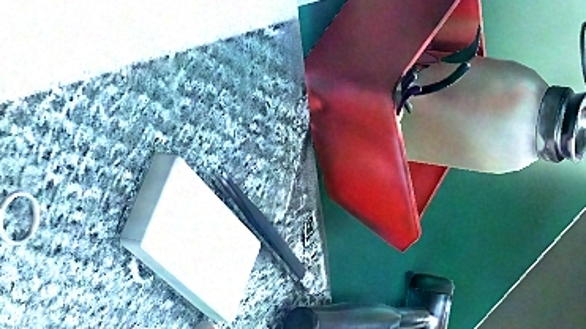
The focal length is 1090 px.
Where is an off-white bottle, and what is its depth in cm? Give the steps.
Position in the image: (556, 130)
Endpoints: (559, 162), (569, 87)
Apparent size = √((569 - 559)² + (162 - 87)²) = 76 px
True size ≈ 4.2 cm
Depth = focal length × true size / apparent size = 1090 × 4.2 / 76 = 60.2 cm
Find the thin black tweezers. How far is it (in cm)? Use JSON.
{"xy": [278, 247], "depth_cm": 57.1}
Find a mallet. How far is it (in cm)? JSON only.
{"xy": [409, 320], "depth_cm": 73.0}
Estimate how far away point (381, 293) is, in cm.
74.3
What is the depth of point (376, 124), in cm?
56.9
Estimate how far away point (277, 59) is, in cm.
54.4
